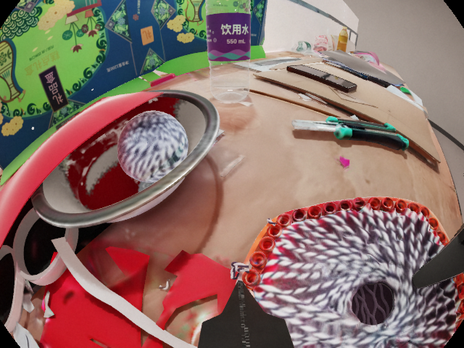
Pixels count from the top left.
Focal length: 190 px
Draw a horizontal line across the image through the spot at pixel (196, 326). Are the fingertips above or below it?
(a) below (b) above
(b) above

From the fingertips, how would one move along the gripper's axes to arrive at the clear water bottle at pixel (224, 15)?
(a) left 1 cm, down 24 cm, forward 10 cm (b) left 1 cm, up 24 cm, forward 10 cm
(b) left 1 cm, up 24 cm, forward 10 cm

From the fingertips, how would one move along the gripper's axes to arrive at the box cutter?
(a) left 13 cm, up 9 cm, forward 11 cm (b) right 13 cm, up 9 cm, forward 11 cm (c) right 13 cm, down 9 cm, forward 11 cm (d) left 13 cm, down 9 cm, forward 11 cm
(b) right 13 cm, up 9 cm, forward 11 cm

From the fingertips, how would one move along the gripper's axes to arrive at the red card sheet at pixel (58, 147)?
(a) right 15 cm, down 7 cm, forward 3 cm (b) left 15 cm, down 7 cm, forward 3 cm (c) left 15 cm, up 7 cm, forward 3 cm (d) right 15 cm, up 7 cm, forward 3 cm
(c) left 15 cm, up 7 cm, forward 3 cm

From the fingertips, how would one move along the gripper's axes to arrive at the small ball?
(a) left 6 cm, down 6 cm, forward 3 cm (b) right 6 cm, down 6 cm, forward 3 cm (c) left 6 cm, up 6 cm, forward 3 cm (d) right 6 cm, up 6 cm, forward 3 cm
(c) left 6 cm, up 6 cm, forward 3 cm

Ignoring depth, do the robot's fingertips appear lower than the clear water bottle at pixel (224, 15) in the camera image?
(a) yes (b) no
(a) yes

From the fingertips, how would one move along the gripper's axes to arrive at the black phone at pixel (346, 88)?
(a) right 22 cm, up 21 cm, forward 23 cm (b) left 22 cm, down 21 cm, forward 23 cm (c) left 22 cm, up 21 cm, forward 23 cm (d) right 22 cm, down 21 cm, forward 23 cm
(a) right 22 cm, up 21 cm, forward 23 cm

